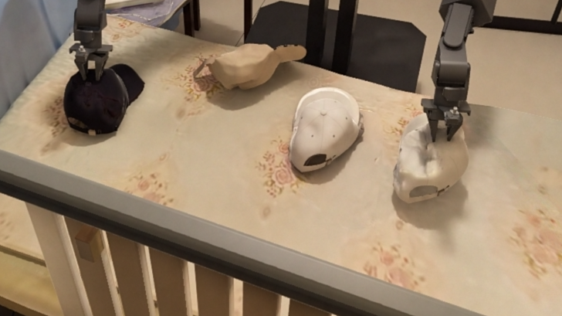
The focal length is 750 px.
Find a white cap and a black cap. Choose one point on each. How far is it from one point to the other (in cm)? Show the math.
White cap: pixel (427, 168), depth ≈ 171.3 cm
Black cap: pixel (111, 96), depth ≈ 194.8 cm
Gap across the image ≈ 77.0 cm
Depth gap = 194.8 - 171.3 = 23.5 cm
Distance = √(gap across the image² + depth gap²) = √(77.0² + 23.5²) = 80.5 cm
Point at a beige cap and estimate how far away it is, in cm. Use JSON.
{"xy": [257, 65], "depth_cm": 198.2}
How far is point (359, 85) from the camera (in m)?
2.083
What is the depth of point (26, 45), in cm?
207.3
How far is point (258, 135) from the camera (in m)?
1.973
